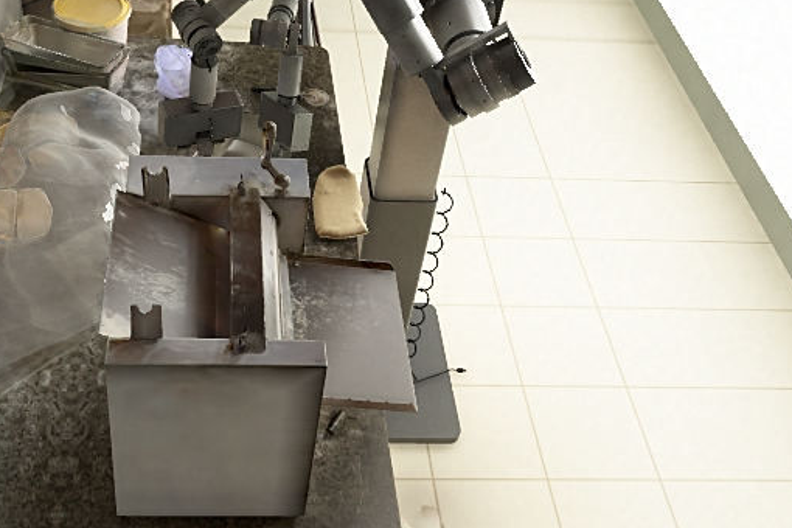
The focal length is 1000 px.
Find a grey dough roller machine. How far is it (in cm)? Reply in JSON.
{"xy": [249, 295], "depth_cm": 149.0}
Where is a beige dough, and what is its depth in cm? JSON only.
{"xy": [334, 218], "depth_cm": 215.9}
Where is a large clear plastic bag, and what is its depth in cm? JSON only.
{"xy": [52, 193], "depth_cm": 199.9}
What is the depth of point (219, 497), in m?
1.61
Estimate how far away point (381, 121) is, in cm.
223.5
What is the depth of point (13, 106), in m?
2.41
